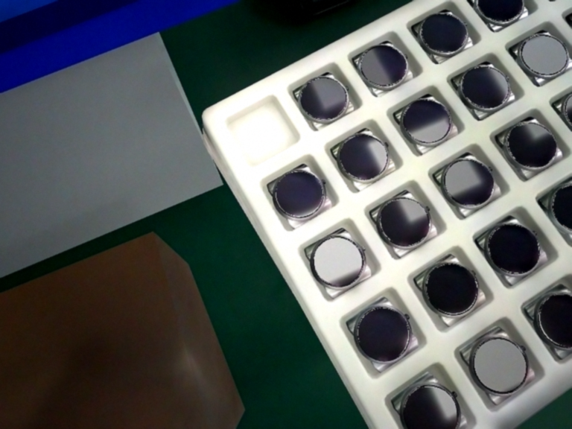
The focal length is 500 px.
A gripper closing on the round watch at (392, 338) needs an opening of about 2.1 inches.
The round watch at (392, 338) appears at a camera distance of 16.8 inches.
